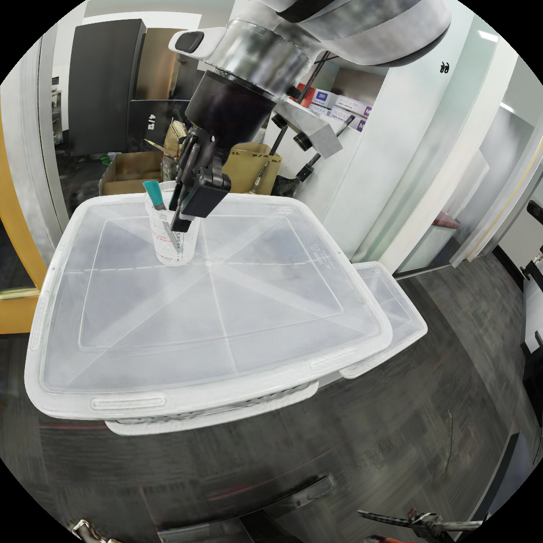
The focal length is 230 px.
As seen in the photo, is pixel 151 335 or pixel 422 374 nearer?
pixel 151 335

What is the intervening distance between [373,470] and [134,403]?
1.015 meters

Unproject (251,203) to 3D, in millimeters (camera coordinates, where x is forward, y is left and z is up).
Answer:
(530, 48, 165)

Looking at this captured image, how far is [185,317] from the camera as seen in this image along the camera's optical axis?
0.953ft

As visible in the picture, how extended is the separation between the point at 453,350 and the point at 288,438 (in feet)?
4.648

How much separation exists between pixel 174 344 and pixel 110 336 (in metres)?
0.087

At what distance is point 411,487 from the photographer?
1.843 feet

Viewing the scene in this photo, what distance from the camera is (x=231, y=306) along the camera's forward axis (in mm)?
323

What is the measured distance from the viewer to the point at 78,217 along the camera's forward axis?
33.1 cm

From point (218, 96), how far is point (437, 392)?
158.6cm

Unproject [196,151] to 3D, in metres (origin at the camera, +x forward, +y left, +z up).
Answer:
(0.185, 0.071, 0.113)

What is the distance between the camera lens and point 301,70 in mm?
134

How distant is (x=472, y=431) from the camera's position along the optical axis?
78.4cm

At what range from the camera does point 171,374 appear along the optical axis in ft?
0.745

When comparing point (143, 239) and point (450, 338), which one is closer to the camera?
point (143, 239)

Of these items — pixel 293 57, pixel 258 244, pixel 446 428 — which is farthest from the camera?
pixel 446 428

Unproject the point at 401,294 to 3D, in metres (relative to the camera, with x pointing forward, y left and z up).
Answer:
(0.964, -0.626, -0.111)

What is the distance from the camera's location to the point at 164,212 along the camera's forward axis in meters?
0.255

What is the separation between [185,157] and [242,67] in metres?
0.121

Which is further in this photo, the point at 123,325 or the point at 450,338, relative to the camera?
the point at 450,338

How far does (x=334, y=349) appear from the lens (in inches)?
12.26

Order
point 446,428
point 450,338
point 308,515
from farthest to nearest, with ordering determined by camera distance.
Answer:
point 450,338 → point 446,428 → point 308,515

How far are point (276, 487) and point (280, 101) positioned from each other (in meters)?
1.004
